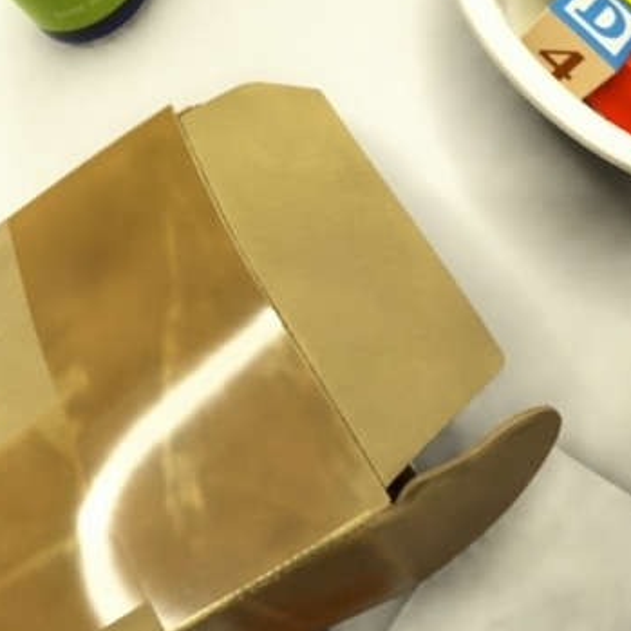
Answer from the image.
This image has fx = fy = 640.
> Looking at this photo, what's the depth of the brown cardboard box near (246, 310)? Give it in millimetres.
The depth is 138 mm.
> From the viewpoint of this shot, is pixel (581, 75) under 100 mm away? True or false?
False.
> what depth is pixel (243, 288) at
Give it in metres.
Roughly 0.140 m.
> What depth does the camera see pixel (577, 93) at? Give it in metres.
Roughly 0.189 m.
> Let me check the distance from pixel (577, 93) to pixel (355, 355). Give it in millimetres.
124 mm or so.
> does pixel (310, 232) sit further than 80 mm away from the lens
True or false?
True.
